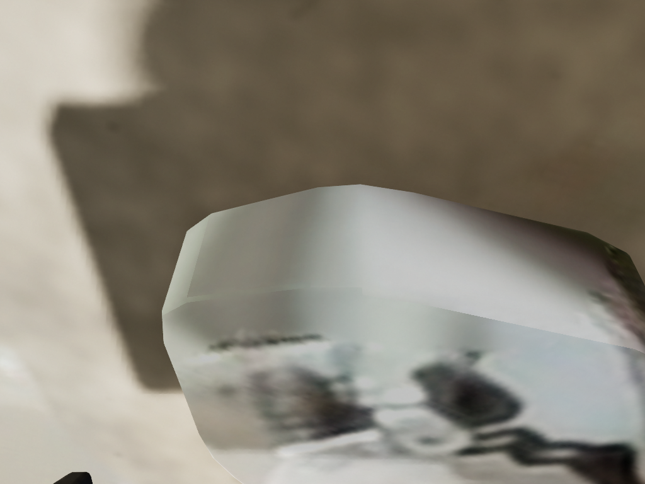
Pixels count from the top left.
depth from camera for the spot at pixel x=191, y=304
(Unit: centimeters) Just the number.
11.0

Tell me the distance between the spot at pixel x=629, y=473 and the spot at pixel x=191, y=304. (Unit: centimeters) Just the number.
8.2

distance from camera to the spot at pixel x=629, y=473 in centimeters? Just the number.
12.8

Is the spot at pixel x=401, y=305 out past 5.1 centimetres from the camera? Answer yes or no.
Yes

What's the depth of the spot at pixel x=448, y=350 in this frame in centimeters? Just the number.
10.9

Is the spot at pixel x=421, y=280 in excess of 5 centimetres from the lens? Answer yes or no.
Yes

